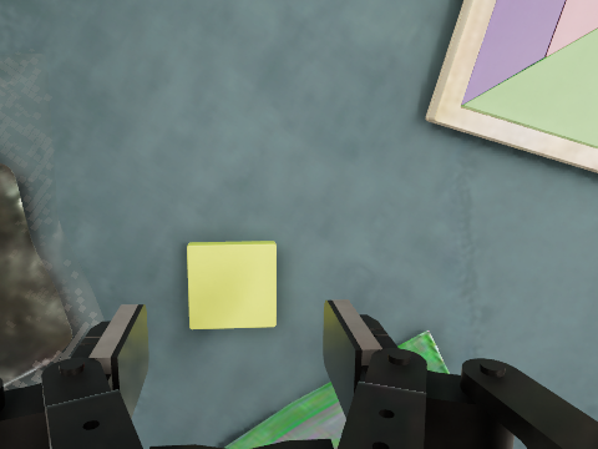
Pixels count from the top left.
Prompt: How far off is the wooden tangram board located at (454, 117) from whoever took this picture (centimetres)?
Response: It's 19.4 centimetres away.

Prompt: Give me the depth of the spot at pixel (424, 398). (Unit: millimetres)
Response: About 88 millimetres.

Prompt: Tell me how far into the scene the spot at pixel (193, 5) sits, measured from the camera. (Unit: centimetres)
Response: Maybe 18.1 centimetres.

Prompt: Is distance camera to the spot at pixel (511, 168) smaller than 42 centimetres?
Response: Yes

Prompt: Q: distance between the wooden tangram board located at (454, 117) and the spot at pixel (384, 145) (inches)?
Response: Approximately 1.1 inches.

